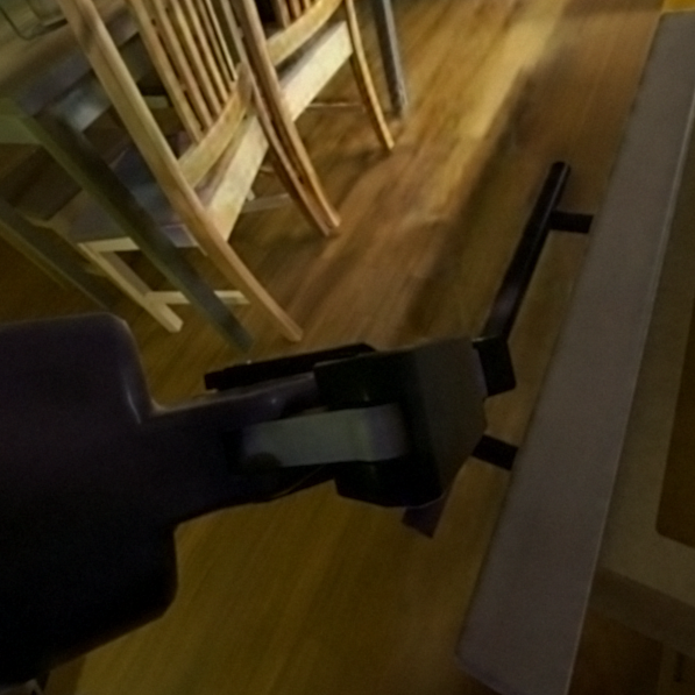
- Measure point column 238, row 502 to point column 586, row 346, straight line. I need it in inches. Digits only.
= 3.4
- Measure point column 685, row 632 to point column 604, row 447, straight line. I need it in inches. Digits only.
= 2.6
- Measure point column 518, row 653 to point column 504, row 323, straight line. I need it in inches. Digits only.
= 4.7
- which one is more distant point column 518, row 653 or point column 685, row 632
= point column 685, row 632
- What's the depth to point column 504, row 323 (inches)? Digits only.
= 6.7
